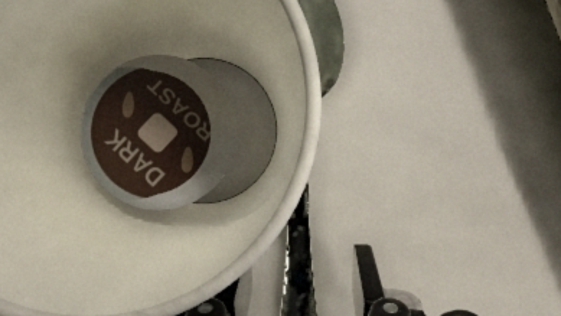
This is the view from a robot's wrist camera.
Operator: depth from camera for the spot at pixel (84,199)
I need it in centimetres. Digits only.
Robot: 15.1
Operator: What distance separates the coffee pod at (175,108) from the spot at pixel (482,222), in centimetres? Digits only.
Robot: 13.7
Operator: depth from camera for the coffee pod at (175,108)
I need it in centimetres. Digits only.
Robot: 15.5
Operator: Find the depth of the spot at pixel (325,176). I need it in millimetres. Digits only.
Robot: 205
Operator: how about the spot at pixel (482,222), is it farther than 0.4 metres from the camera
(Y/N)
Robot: N
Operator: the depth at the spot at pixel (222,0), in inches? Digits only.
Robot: 5.1
